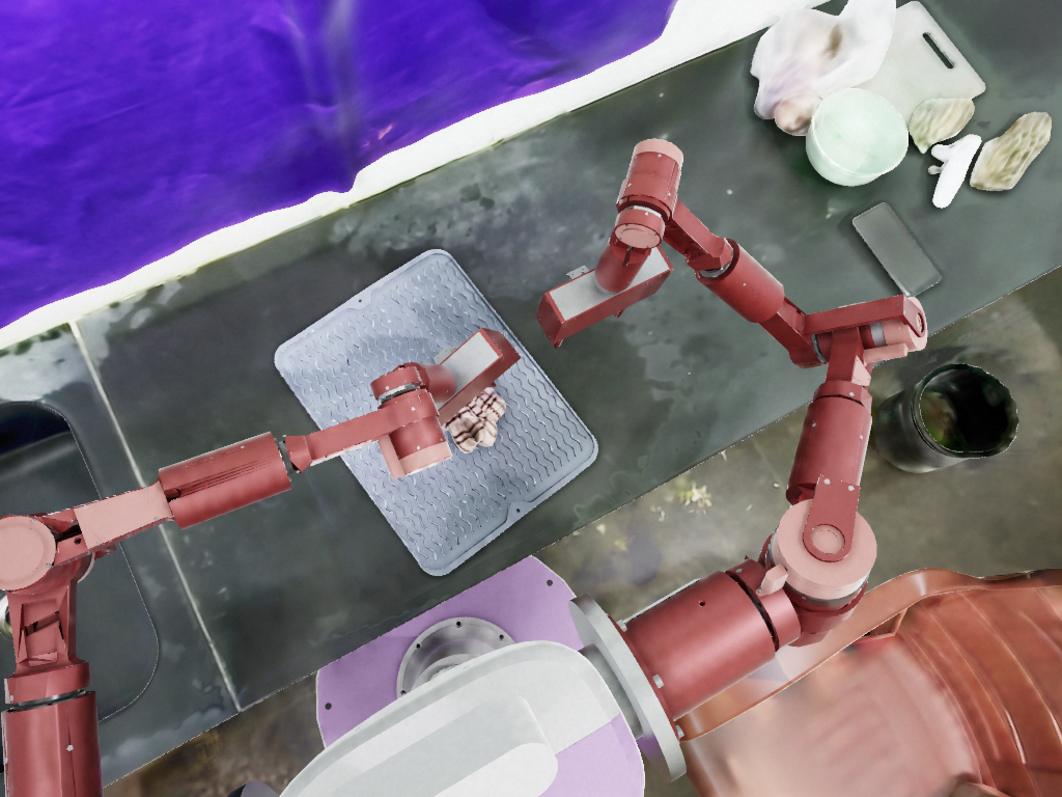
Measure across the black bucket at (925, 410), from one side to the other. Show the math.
Real size ≈ 23.9 cm
Edges: (933, 370), (955, 463)
Size in the image = √((955 − 933)² + (463 − 370)²) = 96 px
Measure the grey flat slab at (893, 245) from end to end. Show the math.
Real size ≈ 15.4 cm
Edges: (868, 210), (925, 289)
Size in the image = √((925 − 868)² + (289 − 210)²) = 97 px
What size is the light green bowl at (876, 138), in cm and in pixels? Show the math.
Real size ≈ 15.7 cm
Edges: (808, 158), (899, 113)
Size in the image = √((899 − 808)² + (158 − 113)²) = 102 px
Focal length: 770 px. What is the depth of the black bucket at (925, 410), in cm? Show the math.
Distance = focal length × real size / size in the image = 770 × 23.9 / 96 = 191.7 cm
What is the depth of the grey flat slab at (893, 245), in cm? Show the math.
Distance = focal length × real size / size in the image = 770 × 15.4 / 97 = 122.2 cm
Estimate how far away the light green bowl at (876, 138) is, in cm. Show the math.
Distance = focal length × real size / size in the image = 770 × 15.7 / 102 = 118.5 cm
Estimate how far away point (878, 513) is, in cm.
197.8
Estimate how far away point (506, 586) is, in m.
1.550
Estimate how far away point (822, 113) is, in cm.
124.7
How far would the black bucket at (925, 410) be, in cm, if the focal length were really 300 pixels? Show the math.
Distance = focal length × real size / size in the image = 300 × 23.9 / 96 = 74.7 cm
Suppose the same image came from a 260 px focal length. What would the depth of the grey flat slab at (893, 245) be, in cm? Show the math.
Distance = focal length × real size / size in the image = 260 × 15.4 / 97 = 41.3 cm
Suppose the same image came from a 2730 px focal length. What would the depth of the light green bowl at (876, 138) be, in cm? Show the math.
Distance = focal length × real size / size in the image = 2730 × 15.7 / 102 = 420.2 cm
